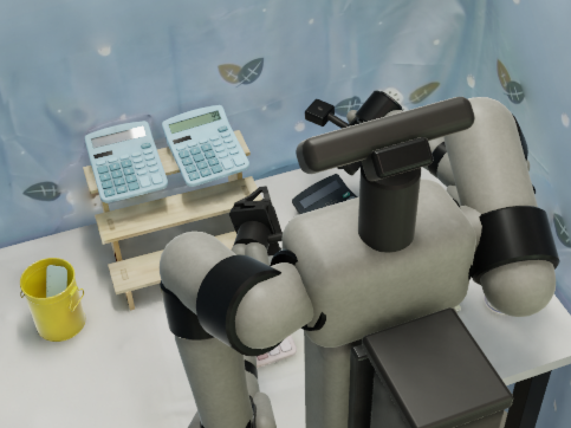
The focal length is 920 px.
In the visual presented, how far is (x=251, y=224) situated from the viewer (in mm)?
1534

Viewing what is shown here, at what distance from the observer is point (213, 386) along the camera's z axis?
43.13 inches

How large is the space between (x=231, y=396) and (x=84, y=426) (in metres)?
0.470

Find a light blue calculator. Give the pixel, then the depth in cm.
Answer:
[121, 172], 162.9 cm

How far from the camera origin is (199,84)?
1.699m

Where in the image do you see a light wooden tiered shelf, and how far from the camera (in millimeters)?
(130, 226), 1641 millimeters

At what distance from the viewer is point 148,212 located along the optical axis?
166.6 centimetres

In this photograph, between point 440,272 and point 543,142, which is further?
point 543,142

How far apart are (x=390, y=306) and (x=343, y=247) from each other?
92 mm

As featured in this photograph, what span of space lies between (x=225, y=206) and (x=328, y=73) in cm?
35.5

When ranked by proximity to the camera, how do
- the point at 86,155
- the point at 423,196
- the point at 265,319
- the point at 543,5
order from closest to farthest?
1. the point at 265,319
2. the point at 423,196
3. the point at 543,5
4. the point at 86,155

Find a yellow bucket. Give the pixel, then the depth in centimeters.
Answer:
[62,323], 157.6 centimeters

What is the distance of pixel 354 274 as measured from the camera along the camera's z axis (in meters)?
0.952

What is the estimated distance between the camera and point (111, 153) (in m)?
1.654

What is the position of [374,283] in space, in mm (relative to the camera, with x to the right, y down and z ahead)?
(92, 72, 963)

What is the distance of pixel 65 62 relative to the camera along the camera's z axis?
1564 millimetres

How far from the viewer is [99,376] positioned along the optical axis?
1.553m

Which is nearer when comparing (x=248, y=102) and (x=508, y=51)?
(x=508, y=51)

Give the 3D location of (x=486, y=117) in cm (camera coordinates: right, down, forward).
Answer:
(22.7, -10.9, 104.9)

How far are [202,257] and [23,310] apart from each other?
0.765 metres
